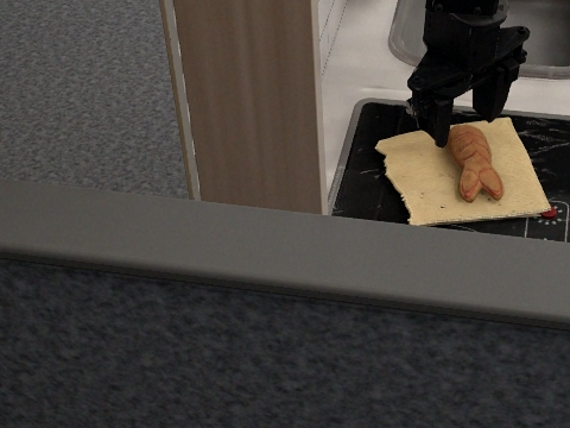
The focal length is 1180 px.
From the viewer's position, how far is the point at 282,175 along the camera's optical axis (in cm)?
65.3

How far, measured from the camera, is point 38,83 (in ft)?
6.95

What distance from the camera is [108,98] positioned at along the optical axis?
207.4 cm

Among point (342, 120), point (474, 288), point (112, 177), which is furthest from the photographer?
point (112, 177)

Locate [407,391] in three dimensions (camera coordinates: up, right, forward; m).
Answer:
(-0.077, 0.054, 0.514)

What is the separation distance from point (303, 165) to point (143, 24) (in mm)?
1654

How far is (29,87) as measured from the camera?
2112 mm

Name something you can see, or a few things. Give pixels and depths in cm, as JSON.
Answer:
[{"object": "orange toy", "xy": [472, 157], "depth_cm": 87.7}]

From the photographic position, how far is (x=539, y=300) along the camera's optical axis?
46.6 centimetres

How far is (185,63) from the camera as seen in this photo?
24.40 inches

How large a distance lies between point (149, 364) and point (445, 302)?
15.0cm

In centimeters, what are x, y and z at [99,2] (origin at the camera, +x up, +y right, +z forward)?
(41.1, -36.2, 230.3)

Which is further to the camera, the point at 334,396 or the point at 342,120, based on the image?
the point at 342,120

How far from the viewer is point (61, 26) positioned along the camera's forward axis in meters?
2.25

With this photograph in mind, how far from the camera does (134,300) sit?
51.4 centimetres

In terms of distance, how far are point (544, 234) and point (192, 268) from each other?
42.0cm

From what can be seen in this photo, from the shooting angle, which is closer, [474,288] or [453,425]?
[474,288]
